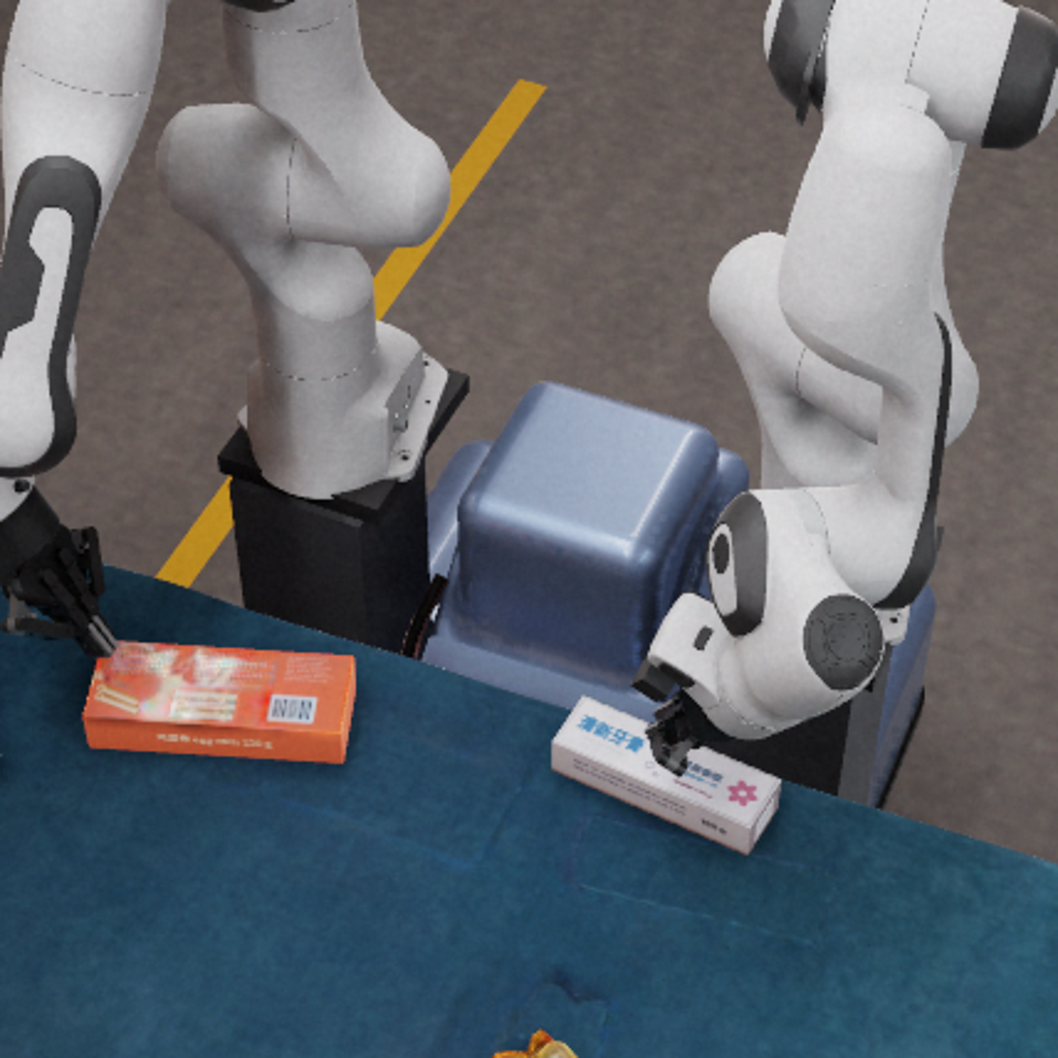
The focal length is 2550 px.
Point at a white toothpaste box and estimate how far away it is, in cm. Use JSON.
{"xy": [720, 812], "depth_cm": 217.4}
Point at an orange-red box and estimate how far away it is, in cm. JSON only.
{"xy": [260, 683], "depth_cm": 223.6}
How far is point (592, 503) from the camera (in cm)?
242.0
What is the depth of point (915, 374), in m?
1.880
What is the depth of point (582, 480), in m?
2.438
